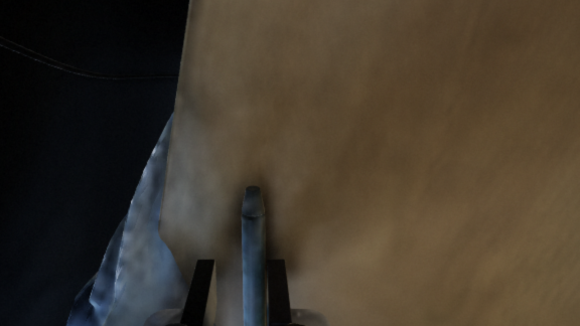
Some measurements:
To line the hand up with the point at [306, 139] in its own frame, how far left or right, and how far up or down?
Move 2.5 centimeters right and 5.7 centimeters up.
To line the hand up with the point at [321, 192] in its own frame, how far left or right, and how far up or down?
It's 3.2 centimeters right and 3.5 centimeters up.
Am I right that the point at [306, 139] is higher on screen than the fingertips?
Yes.
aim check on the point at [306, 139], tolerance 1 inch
no
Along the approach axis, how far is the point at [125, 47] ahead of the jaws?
About 3.9 centimeters.
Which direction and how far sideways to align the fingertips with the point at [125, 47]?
Roughly 5.2 centimeters left for the point at [125, 47].
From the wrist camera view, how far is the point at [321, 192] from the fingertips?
About 4.8 centimeters straight-line.
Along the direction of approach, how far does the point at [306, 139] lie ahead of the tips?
0.7 centimeters ahead.
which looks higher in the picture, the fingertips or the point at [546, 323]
The fingertips are higher in the picture.
